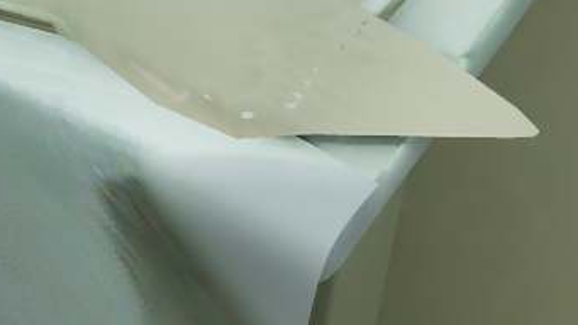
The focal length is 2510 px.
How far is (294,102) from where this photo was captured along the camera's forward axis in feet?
3.086

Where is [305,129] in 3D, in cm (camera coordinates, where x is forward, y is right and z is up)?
(93.8, 0.6, 1.2)

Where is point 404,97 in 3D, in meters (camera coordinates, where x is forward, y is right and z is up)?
(0.957, 0.044, 0.025)

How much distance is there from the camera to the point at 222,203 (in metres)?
0.918

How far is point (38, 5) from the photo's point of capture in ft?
3.164

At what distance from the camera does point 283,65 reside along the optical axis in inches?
37.32

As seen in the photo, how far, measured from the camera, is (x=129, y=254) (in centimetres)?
95.3

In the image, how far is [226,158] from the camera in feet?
3.039

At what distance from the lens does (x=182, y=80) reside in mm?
946

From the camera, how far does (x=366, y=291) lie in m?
1.398

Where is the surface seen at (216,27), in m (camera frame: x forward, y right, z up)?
(0.957, -0.028, 0.051)

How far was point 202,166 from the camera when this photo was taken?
3.029ft

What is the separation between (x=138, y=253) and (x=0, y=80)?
3.29 inches
